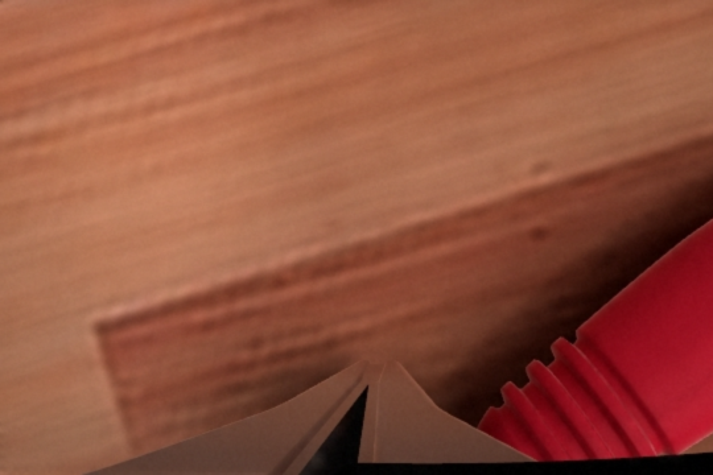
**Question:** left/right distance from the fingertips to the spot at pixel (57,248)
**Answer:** left: 4.8 cm

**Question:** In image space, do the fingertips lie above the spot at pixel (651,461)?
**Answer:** yep

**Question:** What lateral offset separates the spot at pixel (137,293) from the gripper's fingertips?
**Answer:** left: 3.5 cm

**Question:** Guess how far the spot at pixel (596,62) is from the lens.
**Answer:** approximately 12.5 cm

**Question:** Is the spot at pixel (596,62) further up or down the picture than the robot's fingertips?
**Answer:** up

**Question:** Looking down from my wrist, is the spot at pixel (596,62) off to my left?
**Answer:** nope

